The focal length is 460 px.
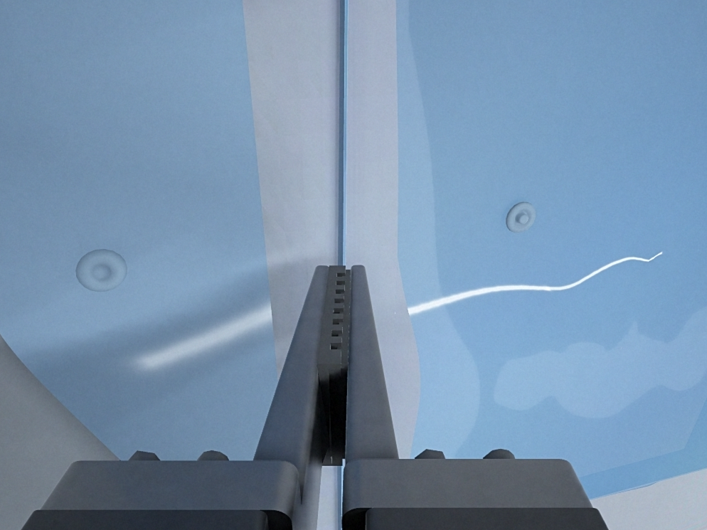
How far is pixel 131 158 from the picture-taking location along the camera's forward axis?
108mm

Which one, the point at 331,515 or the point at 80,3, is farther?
the point at 331,515

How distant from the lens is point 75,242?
4.29 inches

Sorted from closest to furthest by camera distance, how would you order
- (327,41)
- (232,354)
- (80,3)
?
(80,3) < (327,41) < (232,354)

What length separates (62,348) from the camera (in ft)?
0.382

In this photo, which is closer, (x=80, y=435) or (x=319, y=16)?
(x=319, y=16)

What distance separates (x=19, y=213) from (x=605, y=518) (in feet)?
1.035

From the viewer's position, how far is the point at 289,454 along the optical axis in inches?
2.40

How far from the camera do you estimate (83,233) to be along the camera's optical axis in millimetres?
109

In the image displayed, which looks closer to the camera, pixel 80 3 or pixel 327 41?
pixel 80 3

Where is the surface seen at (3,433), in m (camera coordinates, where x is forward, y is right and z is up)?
(0.143, -0.107, -0.052)

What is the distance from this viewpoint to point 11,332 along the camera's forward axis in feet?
0.358

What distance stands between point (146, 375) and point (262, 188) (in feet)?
0.204

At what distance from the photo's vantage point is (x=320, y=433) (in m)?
0.083

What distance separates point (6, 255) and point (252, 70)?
0.228 ft

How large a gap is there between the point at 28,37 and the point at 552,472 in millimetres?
115

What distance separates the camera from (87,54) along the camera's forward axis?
9.6 centimetres

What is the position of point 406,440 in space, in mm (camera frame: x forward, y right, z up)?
(188, 22, -71)

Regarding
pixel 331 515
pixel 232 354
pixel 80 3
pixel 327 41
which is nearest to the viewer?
pixel 80 3

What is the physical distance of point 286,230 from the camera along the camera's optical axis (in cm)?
13.2

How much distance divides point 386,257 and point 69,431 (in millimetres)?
116

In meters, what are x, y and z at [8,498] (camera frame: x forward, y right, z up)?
(0.154, -0.114, -0.077)

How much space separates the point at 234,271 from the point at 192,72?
2.05 inches
